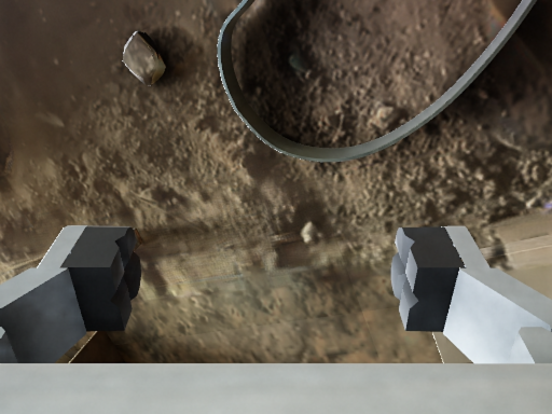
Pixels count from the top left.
The flat metal strip near (223, 65) — depth?
=> 38.1 cm
i need the depth for the loose stone near (138, 55)
=> 40.1 cm
What is the true 3D distance from the loose stone near (138, 55) to the flat metal strip near (223, 65)?
=> 7.6 cm
Please report the distance between the lens and the surface at (426, 129).
=> 38.7 cm
As seen in the photo, which lies farther from the camera: the surface at (119, 345) or the surface at (333, 210)?
=> the surface at (119, 345)
Q: distance between the surface at (14, 60) and the surface at (119, 345)?
=> 33.8 cm
Report the depth value at the surface at (520, 202).
=> 39.3 cm
